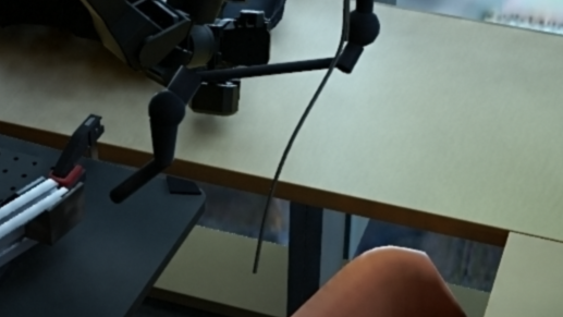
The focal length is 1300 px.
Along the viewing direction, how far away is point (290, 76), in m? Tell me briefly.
The distance between the lens and point (290, 76) is 1.75 meters.

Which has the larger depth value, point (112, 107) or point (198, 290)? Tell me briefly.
Of point (112, 107) and point (198, 290), the more distant from the viewpoint is point (198, 290).

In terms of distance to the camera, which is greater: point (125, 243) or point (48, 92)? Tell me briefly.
Between point (125, 243) and point (48, 92), the one lying at greater depth is point (48, 92).

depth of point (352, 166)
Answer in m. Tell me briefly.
Relative to the camera, point (352, 166) sits at a depth of 1.59 meters.

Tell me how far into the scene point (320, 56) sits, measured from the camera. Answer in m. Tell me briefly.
Along the camera's viewing axis, point (320, 56) is 1.79 meters out.

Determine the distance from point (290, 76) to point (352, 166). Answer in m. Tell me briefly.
As the crow flies, point (290, 76) to point (352, 166) is 0.21 meters.

